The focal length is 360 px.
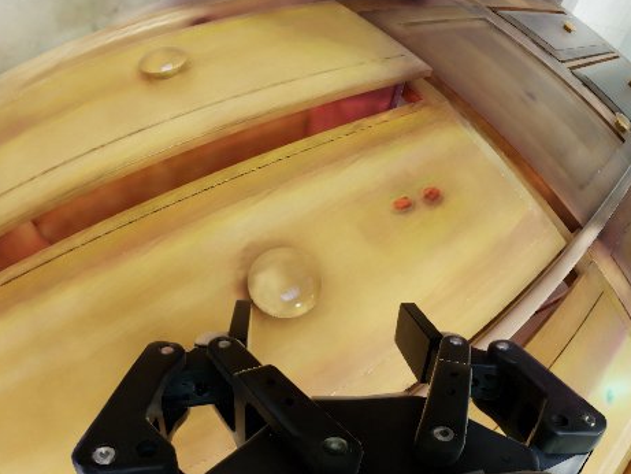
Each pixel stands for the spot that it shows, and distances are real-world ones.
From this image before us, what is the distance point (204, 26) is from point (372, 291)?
33.3 cm

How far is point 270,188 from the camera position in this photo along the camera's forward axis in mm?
266

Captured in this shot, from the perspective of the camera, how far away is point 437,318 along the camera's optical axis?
0.782ft

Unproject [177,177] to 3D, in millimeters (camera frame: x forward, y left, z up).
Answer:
(508, 207, 90)

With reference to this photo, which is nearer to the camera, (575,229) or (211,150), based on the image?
(575,229)

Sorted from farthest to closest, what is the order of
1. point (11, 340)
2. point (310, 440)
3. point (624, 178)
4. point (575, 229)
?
point (624, 178), point (575, 229), point (11, 340), point (310, 440)

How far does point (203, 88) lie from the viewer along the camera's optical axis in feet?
0.91

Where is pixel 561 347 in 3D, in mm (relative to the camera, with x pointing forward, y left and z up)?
(223, -190, -83)

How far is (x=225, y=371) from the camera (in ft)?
0.32

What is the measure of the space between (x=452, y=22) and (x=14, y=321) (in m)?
0.74

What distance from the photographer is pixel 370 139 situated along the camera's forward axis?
12.27 inches

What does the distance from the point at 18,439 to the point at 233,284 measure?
18.8cm

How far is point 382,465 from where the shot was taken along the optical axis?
6.9cm

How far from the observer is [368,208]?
0.889 ft

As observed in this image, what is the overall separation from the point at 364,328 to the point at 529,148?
0.31 m

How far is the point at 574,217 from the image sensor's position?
32.8 centimetres

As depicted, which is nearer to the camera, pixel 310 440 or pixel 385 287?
pixel 310 440
